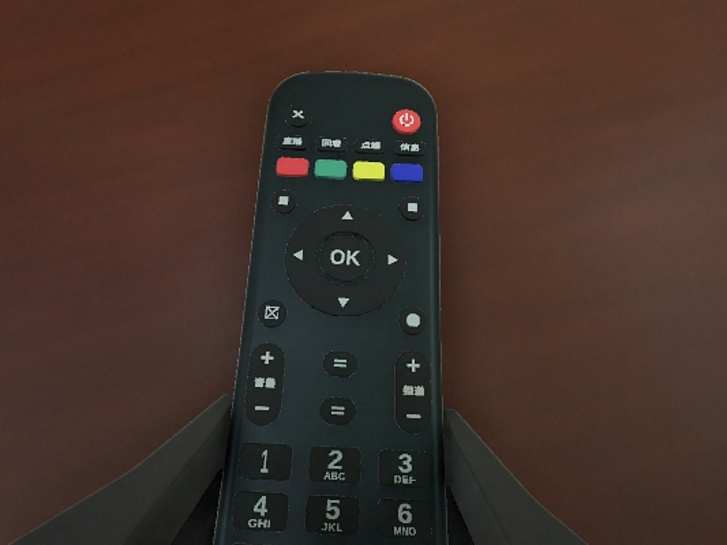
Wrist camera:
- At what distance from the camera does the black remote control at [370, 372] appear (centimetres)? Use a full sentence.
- From the lens, the black remote control at [370, 372] is about 10 cm away.
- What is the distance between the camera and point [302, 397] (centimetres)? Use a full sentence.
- From the lens, point [302, 397] is about 10 cm away.
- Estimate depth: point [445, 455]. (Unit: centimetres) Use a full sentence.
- The estimated depth of point [445, 455] from the camera is 10 cm.
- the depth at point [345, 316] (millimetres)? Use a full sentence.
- The z-distance from the camera to point [345, 316] is 103 mm.
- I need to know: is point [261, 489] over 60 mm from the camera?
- yes
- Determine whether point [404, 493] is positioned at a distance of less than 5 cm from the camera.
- no
